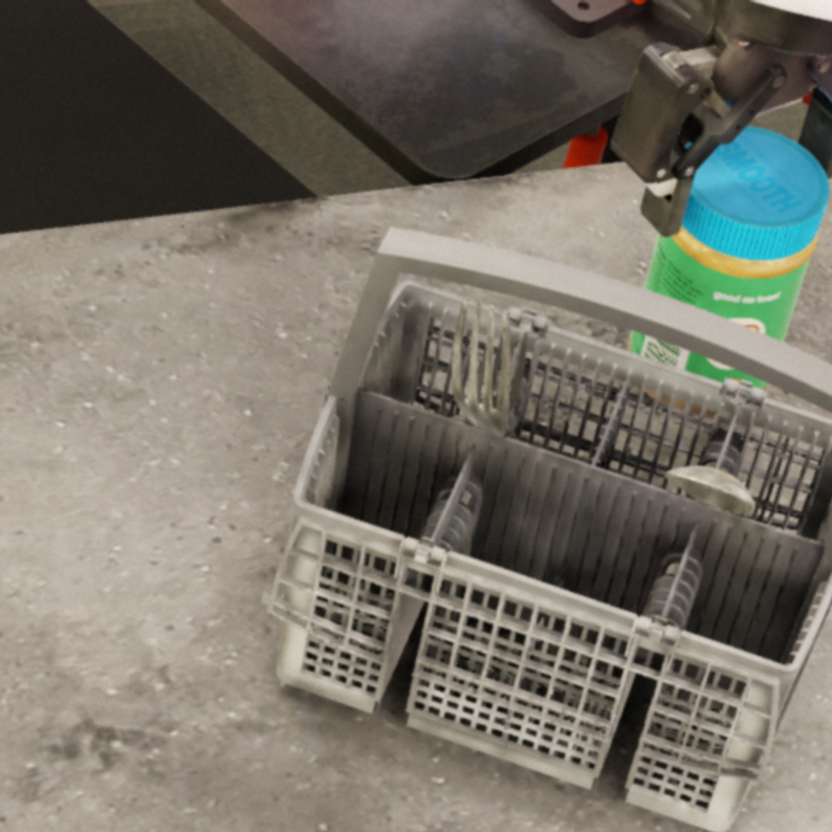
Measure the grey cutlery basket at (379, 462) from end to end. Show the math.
Actual span ≈ 22.8 cm
Edges: (314, 434), (828, 612)
Apparent span = √((828 - 314)² + (612 - 434)²) = 544 px
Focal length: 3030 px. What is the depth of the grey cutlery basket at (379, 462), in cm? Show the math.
Depth = focal length × actual span / apparent span = 3030 × 22.8 / 544 = 127.0 cm
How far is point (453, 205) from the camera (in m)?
1.550
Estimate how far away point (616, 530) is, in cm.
129.2
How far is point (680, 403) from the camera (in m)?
1.464
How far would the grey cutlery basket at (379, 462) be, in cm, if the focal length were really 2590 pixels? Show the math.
Depth = focal length × actual span / apparent span = 2590 × 22.8 / 544 = 108.6 cm
